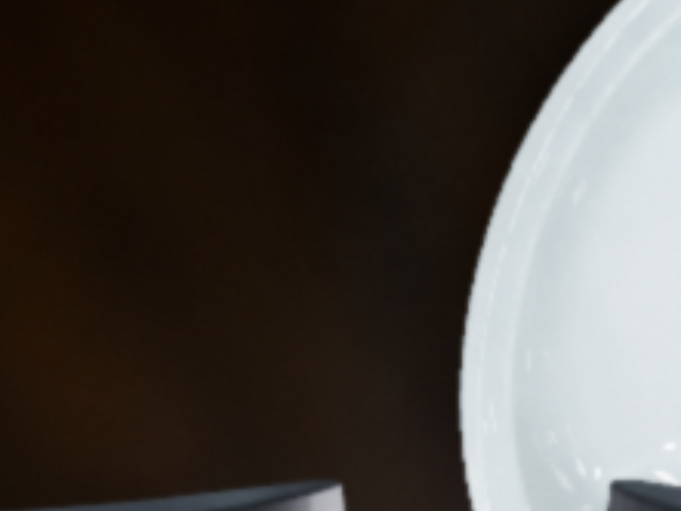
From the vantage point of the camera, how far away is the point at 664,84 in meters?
0.145

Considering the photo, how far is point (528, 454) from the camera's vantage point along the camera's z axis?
0.500 ft

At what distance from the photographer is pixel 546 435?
151 mm

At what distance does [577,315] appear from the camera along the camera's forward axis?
14.7 centimetres

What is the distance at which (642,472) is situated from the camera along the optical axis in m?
0.157

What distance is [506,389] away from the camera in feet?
0.434

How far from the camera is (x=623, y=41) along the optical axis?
0.425 ft
